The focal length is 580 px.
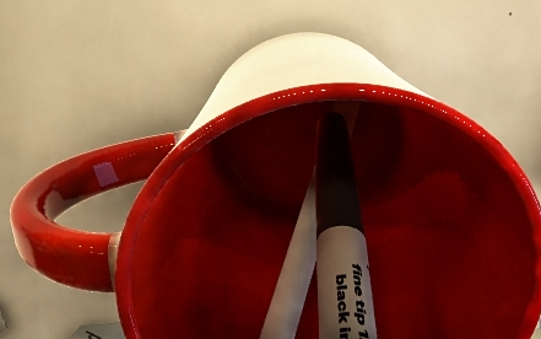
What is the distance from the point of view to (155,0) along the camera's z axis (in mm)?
208

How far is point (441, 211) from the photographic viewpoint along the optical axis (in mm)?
170

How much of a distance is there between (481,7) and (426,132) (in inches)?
2.56

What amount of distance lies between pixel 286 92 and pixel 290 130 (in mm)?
112

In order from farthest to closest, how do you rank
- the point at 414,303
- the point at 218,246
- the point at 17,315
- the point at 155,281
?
the point at 17,315 → the point at 218,246 → the point at 414,303 → the point at 155,281

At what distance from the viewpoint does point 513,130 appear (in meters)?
0.223

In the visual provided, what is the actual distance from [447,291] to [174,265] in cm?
7.3

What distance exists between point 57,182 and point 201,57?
2.82 inches

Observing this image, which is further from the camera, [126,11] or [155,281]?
[126,11]

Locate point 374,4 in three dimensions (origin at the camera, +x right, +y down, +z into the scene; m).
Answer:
(0.037, -0.059, 0.207)

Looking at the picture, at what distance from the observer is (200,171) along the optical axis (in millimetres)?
191

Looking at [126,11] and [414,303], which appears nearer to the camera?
[414,303]

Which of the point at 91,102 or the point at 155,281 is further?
the point at 91,102

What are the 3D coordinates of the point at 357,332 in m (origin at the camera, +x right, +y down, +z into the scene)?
(0.018, 0.033, 0.116)

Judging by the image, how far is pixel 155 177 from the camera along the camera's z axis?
11.0 centimetres

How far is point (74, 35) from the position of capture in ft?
0.698

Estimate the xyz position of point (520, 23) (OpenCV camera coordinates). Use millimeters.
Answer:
(91, -53, 209)

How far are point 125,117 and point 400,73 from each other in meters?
0.105

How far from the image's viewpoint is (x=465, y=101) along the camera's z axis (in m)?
0.219

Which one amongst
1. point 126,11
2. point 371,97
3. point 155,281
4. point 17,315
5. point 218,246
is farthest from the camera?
point 17,315

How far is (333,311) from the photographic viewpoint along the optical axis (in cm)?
12.1

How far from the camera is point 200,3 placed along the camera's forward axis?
0.682ft

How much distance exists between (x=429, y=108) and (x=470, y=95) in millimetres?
124
